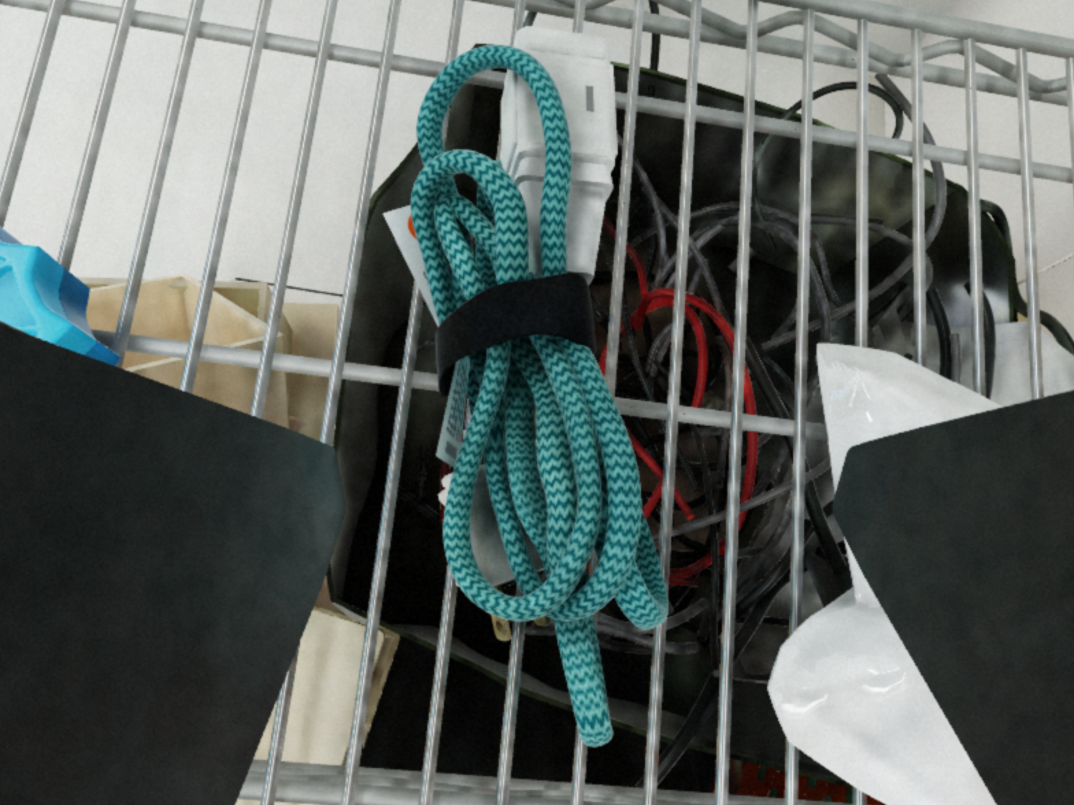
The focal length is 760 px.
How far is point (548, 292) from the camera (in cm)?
17.6
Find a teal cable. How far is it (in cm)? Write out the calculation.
Pixel: (482, 322)
Opposite edges: (488, 45), (548, 624)
Size in pixels = √((548 − 488)² + (624 − 45)²) = 582 px
Real size ≈ 14.2 cm
Distance = focal length × real size / size in pixels = 760 × 14.2 / 582 = 18.5 cm
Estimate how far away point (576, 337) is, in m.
0.177
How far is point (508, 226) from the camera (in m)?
0.176
